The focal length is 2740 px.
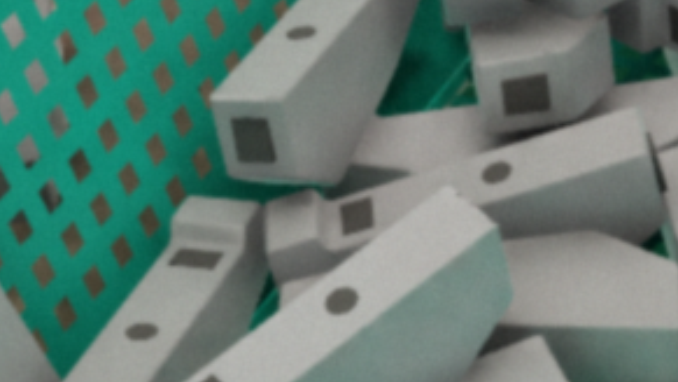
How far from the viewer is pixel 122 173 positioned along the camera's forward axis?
0.322 m

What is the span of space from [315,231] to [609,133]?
3.2 centimetres

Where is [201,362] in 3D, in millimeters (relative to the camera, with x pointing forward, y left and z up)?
(279, 14, -17)

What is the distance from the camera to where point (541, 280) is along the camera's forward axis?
0.280 m

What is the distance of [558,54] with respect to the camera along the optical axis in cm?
29.2

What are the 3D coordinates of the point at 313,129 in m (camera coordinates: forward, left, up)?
(0.289, 0.003, 0.006)

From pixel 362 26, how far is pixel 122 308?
44 mm

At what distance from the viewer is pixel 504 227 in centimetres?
28.6

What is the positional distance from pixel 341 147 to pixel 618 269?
0.114 feet

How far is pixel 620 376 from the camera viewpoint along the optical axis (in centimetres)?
27.8

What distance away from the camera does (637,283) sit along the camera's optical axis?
0.278 meters

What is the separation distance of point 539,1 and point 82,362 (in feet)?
0.225

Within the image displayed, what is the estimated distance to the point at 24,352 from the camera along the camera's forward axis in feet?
0.873

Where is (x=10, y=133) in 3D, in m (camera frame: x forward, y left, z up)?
(0.278, 0.033, 0.006)

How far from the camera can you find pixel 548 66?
293mm

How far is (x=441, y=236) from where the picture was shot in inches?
10.34

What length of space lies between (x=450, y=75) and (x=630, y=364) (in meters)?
0.061
